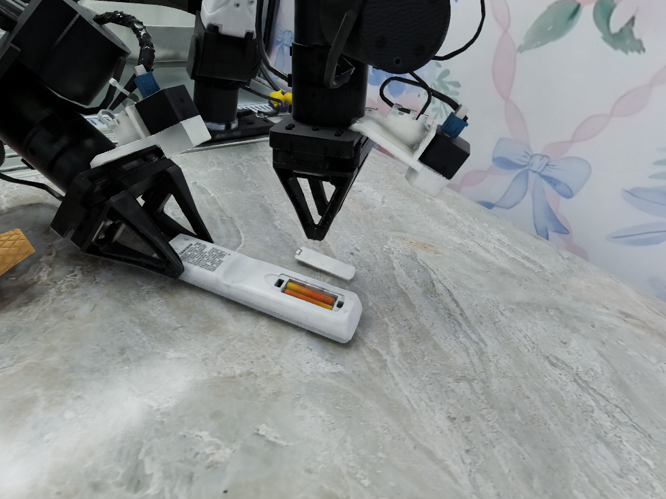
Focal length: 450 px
| the point at (395, 494) → the white remote control at pixel (268, 279) length | 19cm. |
| Distance (the point at (310, 440), the point at (153, 361)) | 12cm. |
| the point at (395, 494) vs the point at (507, 357) farther | The point at (507, 357). |
| the point at (104, 459) ↔ the point at (315, 97) distance | 27cm. |
